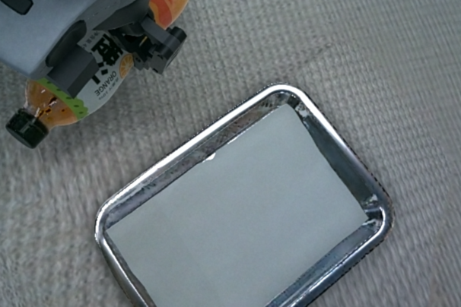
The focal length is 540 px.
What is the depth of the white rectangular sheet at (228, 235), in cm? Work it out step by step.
True size ≈ 21.5 cm
Endpoints: (149, 293), (328, 164)
Apparent size = √((328 − 149)² + (293 − 164)²) = 221 px
Depth = focal length × true size / apparent size = 540 × 21.5 / 221 = 52.5 cm
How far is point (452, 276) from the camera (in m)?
0.54
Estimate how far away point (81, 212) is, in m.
0.51
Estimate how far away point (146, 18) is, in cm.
38.7
